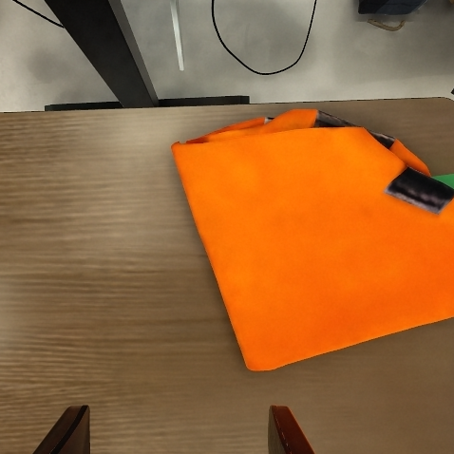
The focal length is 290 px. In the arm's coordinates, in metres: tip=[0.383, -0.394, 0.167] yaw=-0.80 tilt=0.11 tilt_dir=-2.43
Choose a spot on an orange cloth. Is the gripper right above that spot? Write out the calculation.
Orange cloth: pixel (325, 243)
Where the gripper would land: (188, 323)
Offset right in the image ≈ 0.085 m
Offset up in the image ≈ 0.056 m
Image right, in the arm's axes = (cos(yaw), sin(yaw)) = (cos(-0.80), sin(-0.80)) = (0.697, -0.717)
Image up, in the arm's axes = (-sin(yaw), cos(yaw)) = (0.717, 0.697)
Move = offset right × image right + offset up × image up = 0.085 × (0.697, -0.717) + 0.056 × (0.717, 0.697) = (0.099, -0.022) m
Target = tip + move = (0.383, -0.394) + (0.099, -0.022) = (0.482, -0.416) m
Distance to move = √(0.099² + (-0.022)²) = 0.101 m
Lined up (within 0.02 m)? 0.101 ≥ 0.02, so no
